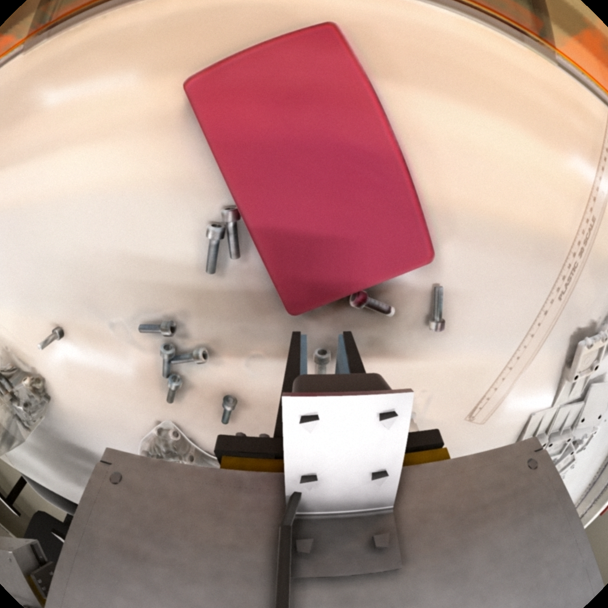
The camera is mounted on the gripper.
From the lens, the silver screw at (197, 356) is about 6.2 inches away.
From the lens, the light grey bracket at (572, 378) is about 6.5 inches away.
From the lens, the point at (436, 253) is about 5.7 inches away.
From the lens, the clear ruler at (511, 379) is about 7.0 inches away.
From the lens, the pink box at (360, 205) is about 4.9 inches away.
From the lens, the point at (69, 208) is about 5.2 inches away.
